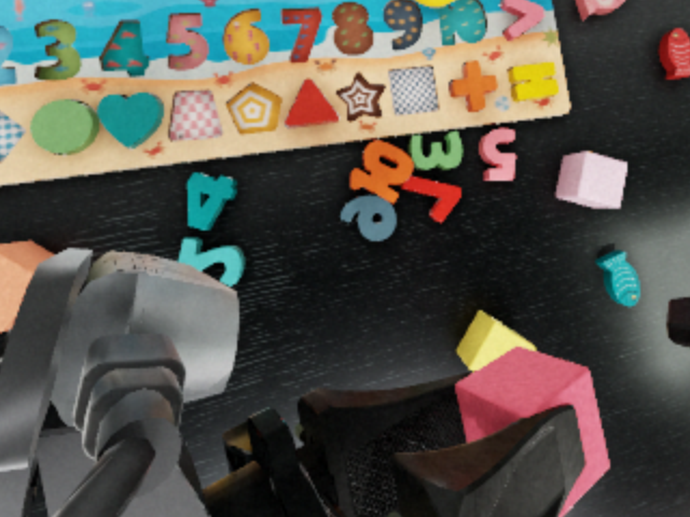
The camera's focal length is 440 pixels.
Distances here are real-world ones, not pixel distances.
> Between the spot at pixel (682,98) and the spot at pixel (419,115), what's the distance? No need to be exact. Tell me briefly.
0.23 m
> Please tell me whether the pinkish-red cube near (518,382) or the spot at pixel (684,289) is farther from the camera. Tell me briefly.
Probably the spot at pixel (684,289).
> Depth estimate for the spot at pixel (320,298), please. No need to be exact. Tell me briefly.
Somewhere near 0.32 m.
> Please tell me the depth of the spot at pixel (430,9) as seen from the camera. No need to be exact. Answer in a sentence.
I'd say 0.29 m.
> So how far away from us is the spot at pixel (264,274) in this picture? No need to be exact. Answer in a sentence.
It's 0.32 m away.
